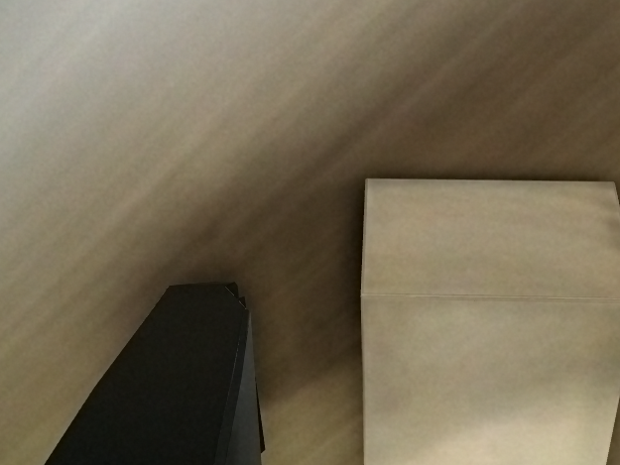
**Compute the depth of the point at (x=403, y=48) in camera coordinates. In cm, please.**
About 12.5 cm from the camera.

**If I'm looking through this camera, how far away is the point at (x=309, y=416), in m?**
Roughly 0.153 m from the viewpoint.

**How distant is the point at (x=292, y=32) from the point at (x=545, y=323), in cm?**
4.1 cm

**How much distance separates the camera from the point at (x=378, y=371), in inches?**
Somewhere near 5.0 in.

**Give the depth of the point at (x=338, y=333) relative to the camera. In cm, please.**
About 14.5 cm.

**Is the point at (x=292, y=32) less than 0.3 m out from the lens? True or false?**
True.

